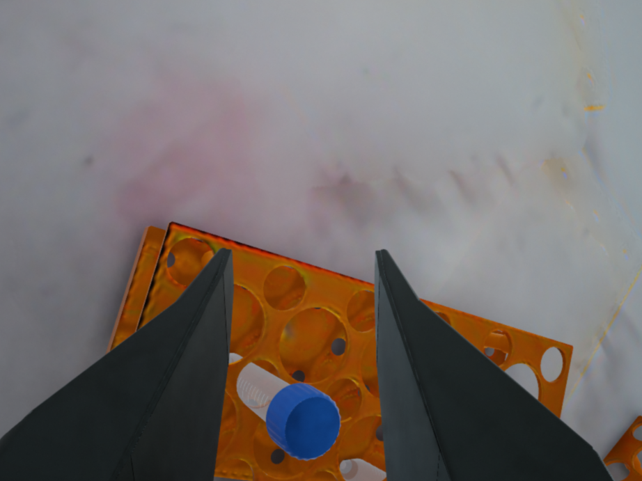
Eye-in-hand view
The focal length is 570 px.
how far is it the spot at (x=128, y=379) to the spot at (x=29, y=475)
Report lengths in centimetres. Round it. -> roughly 2 cm
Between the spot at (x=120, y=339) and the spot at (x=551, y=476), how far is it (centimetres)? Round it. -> Approximately 20 cm.
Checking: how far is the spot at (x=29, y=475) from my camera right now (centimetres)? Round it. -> The spot at (x=29, y=475) sits about 7 cm away.
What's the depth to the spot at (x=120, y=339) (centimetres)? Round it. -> Roughly 24 cm from the viewpoint.
